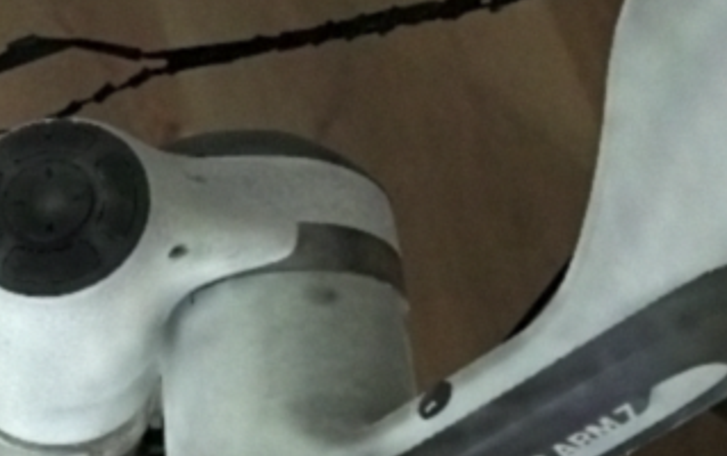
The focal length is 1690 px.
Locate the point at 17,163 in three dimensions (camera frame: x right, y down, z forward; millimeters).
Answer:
(-121, -23, 584)

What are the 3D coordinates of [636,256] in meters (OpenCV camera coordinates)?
(0.080, 0.008, 0.506)

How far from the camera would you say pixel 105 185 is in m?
0.58

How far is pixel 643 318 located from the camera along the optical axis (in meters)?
0.51

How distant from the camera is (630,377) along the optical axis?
0.51m

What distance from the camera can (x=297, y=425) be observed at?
0.58m

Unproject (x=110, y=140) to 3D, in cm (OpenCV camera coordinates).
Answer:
(-8.9, -3.1, 58.9)

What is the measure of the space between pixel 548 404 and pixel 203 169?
16.2cm

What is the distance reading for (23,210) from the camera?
1.891 ft

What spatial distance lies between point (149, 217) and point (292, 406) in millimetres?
82

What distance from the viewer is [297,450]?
57.9cm

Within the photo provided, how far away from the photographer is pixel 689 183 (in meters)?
0.50

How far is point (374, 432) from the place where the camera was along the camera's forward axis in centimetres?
56.7

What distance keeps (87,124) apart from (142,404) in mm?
140

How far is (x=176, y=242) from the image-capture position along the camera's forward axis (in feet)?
1.93
